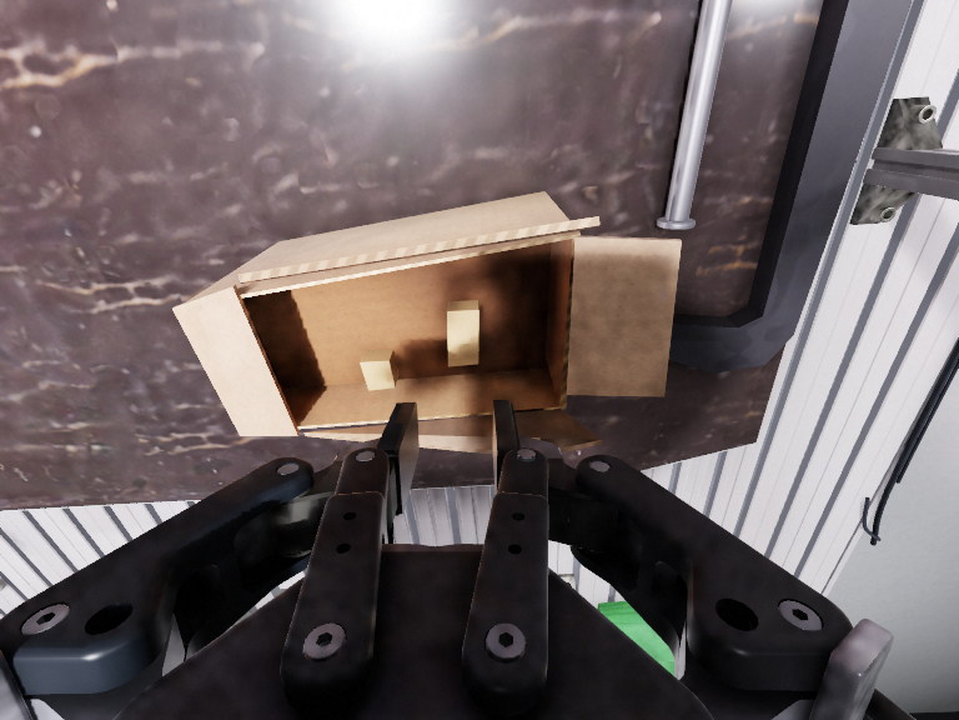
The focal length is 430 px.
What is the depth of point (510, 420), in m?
0.139
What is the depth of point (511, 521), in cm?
8.4
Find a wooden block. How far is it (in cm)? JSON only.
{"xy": [462, 353], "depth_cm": 25.0}
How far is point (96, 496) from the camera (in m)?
0.437
